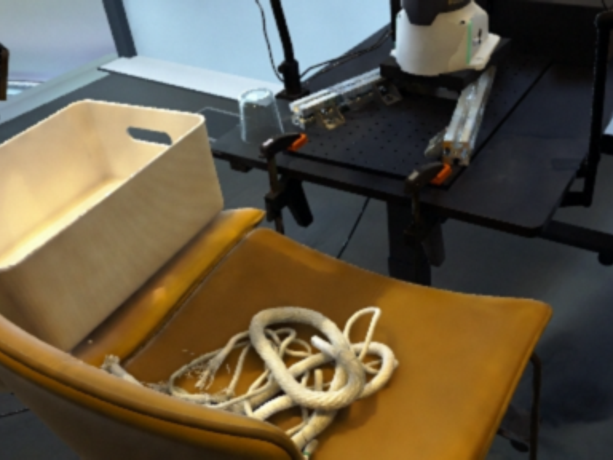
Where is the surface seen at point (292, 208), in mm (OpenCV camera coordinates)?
(-24, -38, 1166)

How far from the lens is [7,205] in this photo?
1032 millimetres

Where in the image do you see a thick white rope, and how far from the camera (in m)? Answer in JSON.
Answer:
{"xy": [348, 392], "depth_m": 0.700}

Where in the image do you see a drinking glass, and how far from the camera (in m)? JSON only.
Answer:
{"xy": [261, 118], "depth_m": 1.134}

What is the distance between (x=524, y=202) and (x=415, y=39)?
14.93 inches

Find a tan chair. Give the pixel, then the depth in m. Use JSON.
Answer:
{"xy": [173, 283], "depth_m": 0.909}

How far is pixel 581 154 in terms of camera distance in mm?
1003

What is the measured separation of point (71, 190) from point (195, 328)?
1.398 feet

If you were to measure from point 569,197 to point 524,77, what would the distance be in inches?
12.94

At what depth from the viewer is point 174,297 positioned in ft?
2.92

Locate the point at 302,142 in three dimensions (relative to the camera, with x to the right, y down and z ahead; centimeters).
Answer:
(-0.7, -14.8, 110.9)

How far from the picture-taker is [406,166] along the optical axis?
3.325ft

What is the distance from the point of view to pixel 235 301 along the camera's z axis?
34.79 inches

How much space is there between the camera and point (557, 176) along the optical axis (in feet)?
3.15

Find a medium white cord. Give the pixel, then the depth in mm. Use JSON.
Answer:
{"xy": [171, 387], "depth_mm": 767}

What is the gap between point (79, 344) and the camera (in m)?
0.86

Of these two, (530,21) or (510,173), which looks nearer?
(510,173)

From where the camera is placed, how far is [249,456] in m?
0.38

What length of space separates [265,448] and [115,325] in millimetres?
546

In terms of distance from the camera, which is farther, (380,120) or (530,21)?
(530,21)

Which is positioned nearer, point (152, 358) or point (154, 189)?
point (152, 358)

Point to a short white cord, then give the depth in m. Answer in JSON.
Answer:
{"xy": [224, 353], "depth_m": 0.805}
